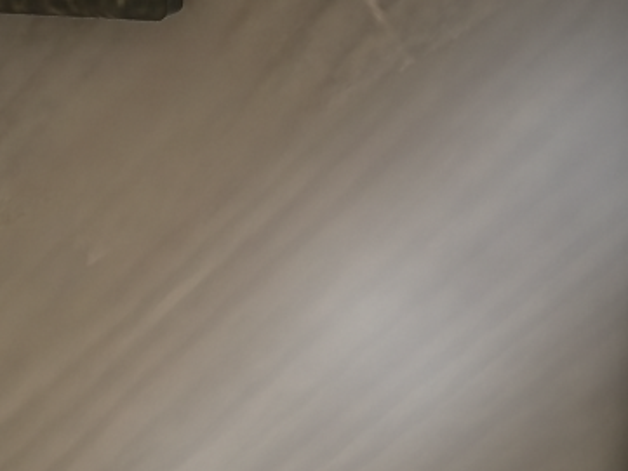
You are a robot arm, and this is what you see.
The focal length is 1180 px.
Operator: Compute the depth of the point at x=559, y=296 in camera coordinates. (Unit: millimetres) Tell me briefly.
Robot: 197mm from the camera.
Operator: Report the depth value at the point at x=240, y=395. (Unit: millimetres) Tell me briefly.
Robot: Roughly 212mm from the viewpoint.
Operator: Between the point at x=277, y=9 and the point at x=331, y=240, what's the distance, in millimetres? Tell me briefly.
Robot: ~40mm
Operator: quick q: the point at x=277, y=9 under 80mm from the cam? (yes/no)
Robot: no
Operator: Please verify whether the lens is less than 100mm from the point at x=341, y=277. (yes/no)
Robot: no
Operator: Distance of the point at x=331, y=240 from camera < 97mm? (yes/no)
Robot: no
